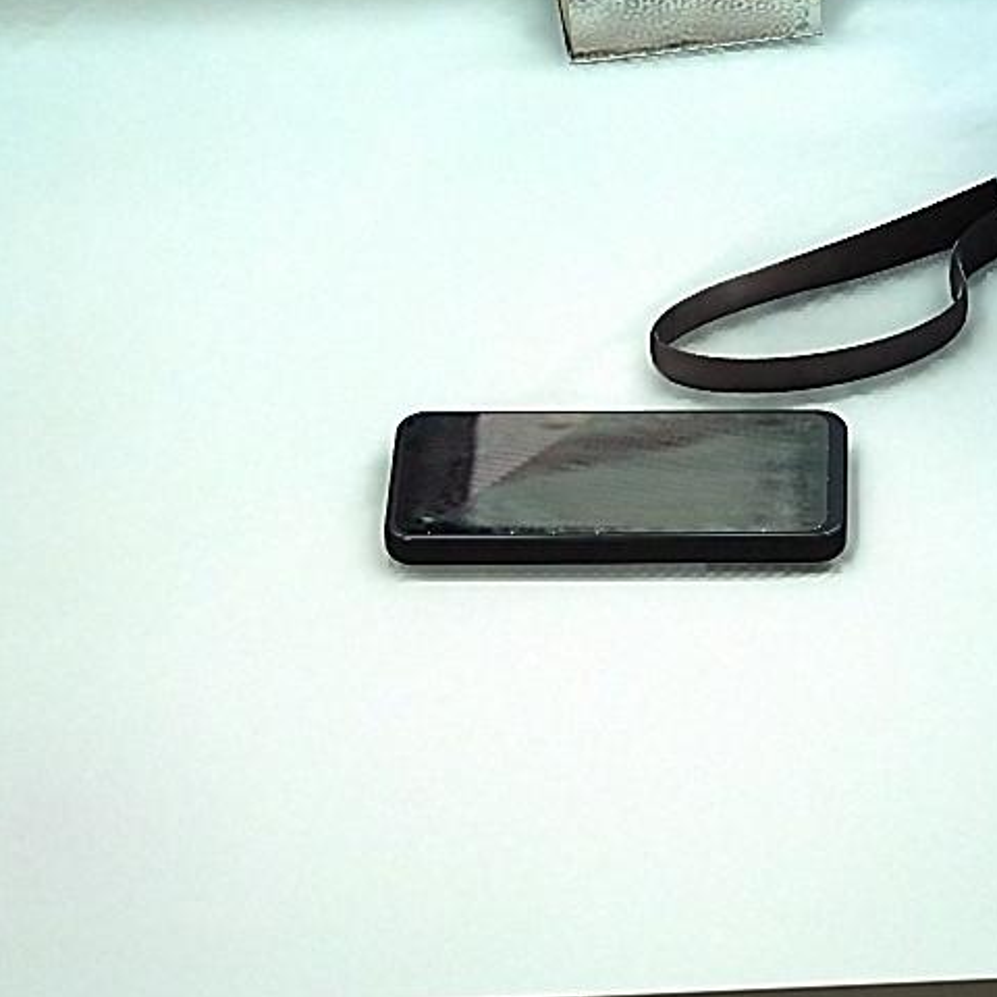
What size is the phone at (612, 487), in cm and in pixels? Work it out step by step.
Actual span ~ 16.1 cm
Opposite edges: (388, 487), (846, 487)
Span in pixels = 846 - 388 = 458 px
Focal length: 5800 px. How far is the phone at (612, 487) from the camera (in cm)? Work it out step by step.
Depth = focal length * actual span / span in pixels = 5800 * 16.1 / 458 = 203.9 cm
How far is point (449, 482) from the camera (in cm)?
204.2
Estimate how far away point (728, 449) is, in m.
2.052
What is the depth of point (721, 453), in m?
2.050
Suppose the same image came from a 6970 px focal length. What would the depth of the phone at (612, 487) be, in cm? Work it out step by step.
Depth = focal length * actual span / span in pixels = 6970 * 16.1 / 458 = 245.0 cm
